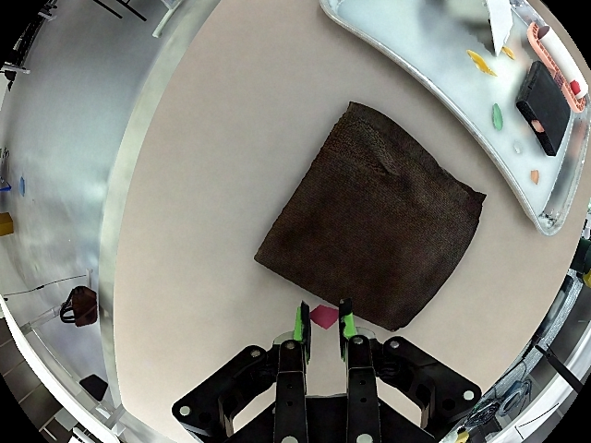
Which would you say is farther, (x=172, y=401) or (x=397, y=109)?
(x=172, y=401)

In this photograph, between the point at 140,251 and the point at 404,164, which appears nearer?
the point at 404,164

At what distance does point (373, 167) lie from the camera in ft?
0.55

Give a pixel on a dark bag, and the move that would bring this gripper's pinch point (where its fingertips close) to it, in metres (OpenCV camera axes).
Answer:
(77, 295), offset (-1.670, 0.495, 0.945)

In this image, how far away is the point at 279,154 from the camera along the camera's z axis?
0.18 metres

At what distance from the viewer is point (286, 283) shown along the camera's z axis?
20.2 cm

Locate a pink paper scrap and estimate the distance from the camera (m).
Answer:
(329,317), 0.152 m

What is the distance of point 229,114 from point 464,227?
0.771ft

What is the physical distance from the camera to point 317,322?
0.15 meters

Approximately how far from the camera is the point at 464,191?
16.4cm

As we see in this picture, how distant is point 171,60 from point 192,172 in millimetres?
1406

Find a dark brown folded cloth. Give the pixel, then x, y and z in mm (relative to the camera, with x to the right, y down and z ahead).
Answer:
(393,197), at (79, -20, 171)

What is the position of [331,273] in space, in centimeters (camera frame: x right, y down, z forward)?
(3.0, 4.3, 18.5)

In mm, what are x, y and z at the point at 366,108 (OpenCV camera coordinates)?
(57, -91, 162)

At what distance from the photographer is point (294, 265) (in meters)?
0.19

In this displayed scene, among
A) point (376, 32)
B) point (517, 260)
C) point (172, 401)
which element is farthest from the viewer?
point (172, 401)

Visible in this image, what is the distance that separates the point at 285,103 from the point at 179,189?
125 mm

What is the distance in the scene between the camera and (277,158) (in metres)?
0.18

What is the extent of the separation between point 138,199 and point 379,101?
255 millimetres

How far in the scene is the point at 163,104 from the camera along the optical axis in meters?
0.18
